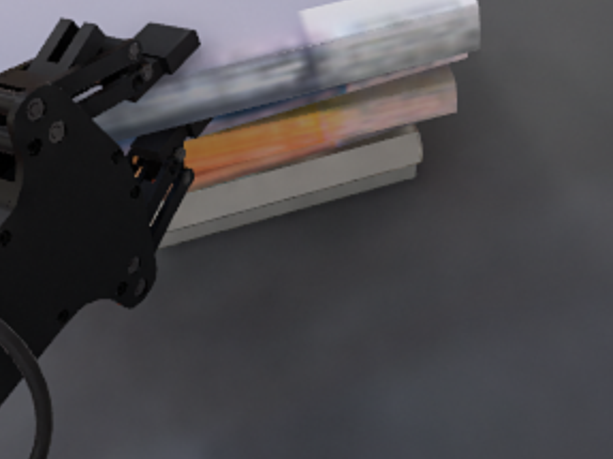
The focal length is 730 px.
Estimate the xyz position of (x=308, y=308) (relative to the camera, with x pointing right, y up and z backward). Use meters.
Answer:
(0.002, -0.036, -0.352)

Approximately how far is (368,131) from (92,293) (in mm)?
148

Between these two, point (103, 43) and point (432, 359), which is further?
point (432, 359)

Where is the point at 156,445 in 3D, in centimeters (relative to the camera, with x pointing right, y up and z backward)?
(-6.0, -8.8, -32.4)

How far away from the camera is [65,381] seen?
354 millimetres

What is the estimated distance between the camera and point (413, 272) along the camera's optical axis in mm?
352

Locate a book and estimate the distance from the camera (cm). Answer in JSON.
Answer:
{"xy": [374, 152], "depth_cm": 34.7}

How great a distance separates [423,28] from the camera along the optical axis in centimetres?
24.8

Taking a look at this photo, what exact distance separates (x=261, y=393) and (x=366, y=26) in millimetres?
167

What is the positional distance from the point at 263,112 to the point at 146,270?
3.73 inches

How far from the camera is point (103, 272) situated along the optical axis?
239mm

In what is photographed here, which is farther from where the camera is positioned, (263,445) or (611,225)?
(611,225)

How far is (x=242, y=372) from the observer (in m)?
0.34

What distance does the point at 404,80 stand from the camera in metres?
0.32

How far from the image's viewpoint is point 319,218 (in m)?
0.39

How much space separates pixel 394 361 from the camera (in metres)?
0.33

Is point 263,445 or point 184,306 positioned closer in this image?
point 263,445

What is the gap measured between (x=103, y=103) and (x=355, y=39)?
8.5 centimetres
